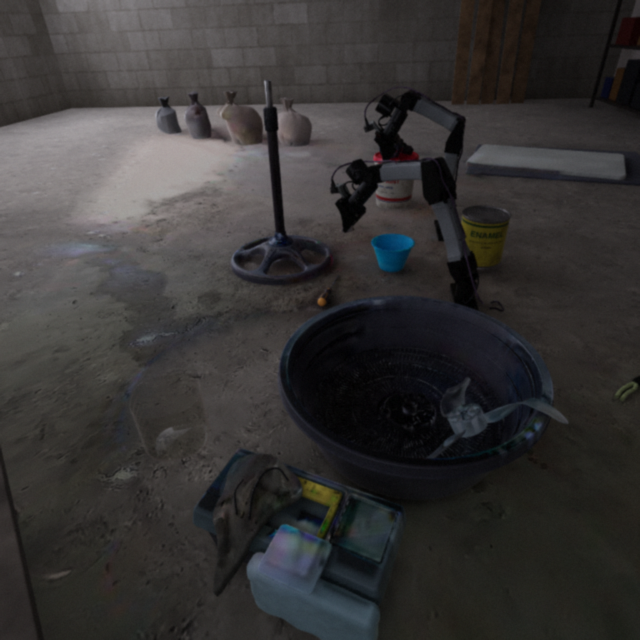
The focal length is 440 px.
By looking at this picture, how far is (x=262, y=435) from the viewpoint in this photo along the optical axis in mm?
1053

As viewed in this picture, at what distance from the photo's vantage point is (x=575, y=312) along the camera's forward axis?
1.444 m

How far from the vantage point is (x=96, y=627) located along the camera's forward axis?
72.3 centimetres

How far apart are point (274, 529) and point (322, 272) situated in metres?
1.142

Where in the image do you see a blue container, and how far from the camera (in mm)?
(391, 247), 1775 mm

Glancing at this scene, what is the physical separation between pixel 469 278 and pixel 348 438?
72.8cm

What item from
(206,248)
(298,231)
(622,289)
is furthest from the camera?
(298,231)

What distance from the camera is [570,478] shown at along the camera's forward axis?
3.037 ft

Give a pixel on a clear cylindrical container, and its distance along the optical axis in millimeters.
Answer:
(172, 437), 947 millimeters

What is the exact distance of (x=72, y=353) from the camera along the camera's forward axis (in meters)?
1.350

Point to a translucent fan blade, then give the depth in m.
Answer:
(464,420), 0.898 m

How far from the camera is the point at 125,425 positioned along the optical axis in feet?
3.591

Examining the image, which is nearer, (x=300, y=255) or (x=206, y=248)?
(x=300, y=255)

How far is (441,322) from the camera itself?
1179mm

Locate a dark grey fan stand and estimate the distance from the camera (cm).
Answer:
(281, 242), 176.3 cm

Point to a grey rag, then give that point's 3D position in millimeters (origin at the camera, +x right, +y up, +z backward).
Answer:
(267, 484), at (-92, -287, -775)

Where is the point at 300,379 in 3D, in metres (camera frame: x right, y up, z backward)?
(-0.046, -0.139, -1.035)

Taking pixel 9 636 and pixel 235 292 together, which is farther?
pixel 235 292

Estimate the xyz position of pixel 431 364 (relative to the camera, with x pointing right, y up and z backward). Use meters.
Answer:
(0.297, -0.119, -1.189)

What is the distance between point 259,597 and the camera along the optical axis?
70.5 centimetres

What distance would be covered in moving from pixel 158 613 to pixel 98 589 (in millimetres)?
124

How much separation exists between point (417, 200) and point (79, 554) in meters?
2.159
